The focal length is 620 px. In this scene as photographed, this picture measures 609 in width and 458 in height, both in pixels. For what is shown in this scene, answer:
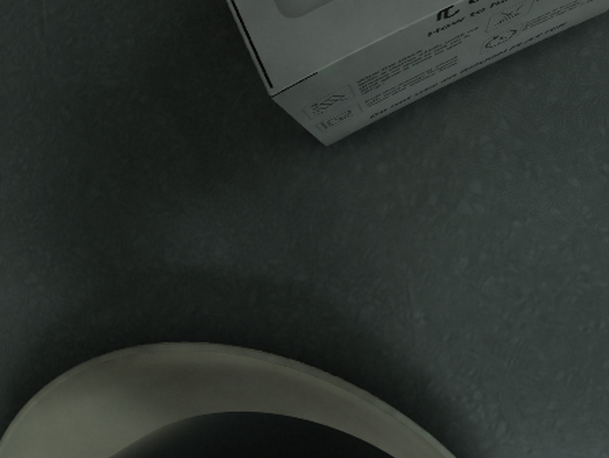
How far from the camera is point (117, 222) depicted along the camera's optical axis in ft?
0.863

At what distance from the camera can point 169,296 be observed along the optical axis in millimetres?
258

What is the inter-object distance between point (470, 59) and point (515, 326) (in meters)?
0.104

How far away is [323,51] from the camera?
153 mm

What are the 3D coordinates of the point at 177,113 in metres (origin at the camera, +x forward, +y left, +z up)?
(0.258, 0.055, 0.048)

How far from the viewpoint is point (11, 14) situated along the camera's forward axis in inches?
10.97

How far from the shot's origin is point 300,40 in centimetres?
15.4

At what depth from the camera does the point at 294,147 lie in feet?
0.811

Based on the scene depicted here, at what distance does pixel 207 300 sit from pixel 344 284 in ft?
0.189

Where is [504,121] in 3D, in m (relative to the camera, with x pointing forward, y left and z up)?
(0.230, -0.077, 0.043)

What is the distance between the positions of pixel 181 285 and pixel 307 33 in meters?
0.136

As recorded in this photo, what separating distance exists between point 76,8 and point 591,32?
231 mm

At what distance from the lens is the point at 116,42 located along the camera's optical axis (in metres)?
0.265

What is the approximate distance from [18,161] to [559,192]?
24.2cm

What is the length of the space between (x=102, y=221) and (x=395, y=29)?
167mm

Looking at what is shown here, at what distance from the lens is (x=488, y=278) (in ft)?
0.758

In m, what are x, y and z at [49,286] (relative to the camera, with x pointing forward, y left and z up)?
(0.270, 0.119, -0.025)

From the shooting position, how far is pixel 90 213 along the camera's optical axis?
0.266 metres
